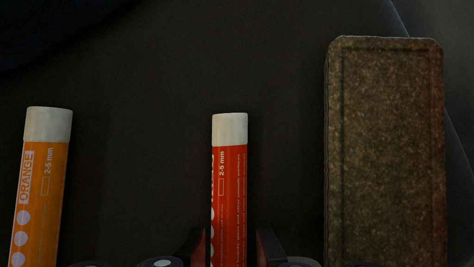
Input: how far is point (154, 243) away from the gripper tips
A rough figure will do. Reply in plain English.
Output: 4 centimeters away.
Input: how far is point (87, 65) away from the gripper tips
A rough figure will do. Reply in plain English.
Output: 12 centimeters away.
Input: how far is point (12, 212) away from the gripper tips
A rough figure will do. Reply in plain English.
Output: 11 centimeters away.
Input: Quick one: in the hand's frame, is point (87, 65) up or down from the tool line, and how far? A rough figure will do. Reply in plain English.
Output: You'd move 9 centimeters up.
